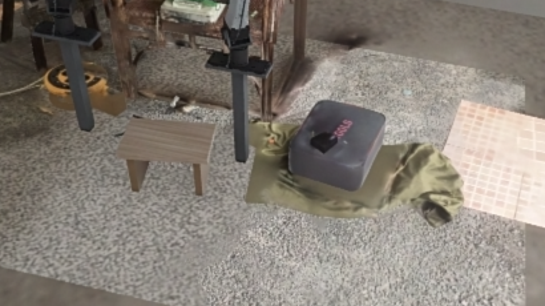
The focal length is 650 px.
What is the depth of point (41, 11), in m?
2.640
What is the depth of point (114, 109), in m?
2.545
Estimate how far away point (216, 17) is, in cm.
237.8
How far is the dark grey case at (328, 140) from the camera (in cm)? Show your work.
True span: about 29.7 cm
Opposite edges: (297, 131), (375, 155)
Apparent span = sqrt((375 - 297)^2 + (155 - 131)^2) = 82 px
Depth = focal length * true span / apparent span = 650 * 29.7 / 82 = 235.4 cm
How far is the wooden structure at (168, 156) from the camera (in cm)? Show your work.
True span: about 30.6 cm
Opposite edges: (115, 153), (209, 160)
Apparent span = sqrt((209 - 115)^2 + (160 - 153)^2) = 94 px
Depth = focal length * true span / apparent span = 650 * 30.6 / 94 = 211.6 cm
